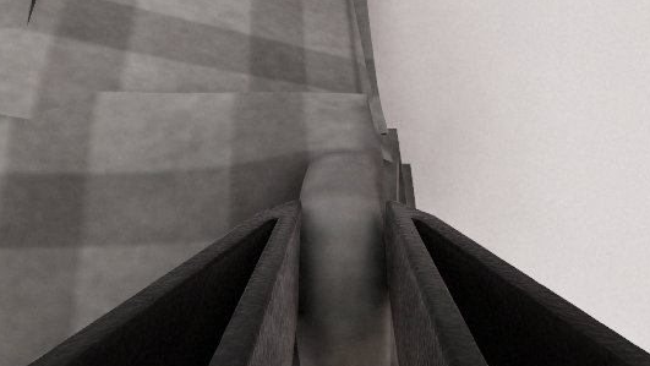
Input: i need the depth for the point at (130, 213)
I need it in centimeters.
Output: 9.3 cm
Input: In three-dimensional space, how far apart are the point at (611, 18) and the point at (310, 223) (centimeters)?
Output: 17.3 cm
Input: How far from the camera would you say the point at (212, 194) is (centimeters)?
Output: 9.3 cm
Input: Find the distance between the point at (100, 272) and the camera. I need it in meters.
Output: 0.089 m
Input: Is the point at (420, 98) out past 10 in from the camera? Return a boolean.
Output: False
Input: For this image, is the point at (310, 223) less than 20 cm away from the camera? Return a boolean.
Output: True
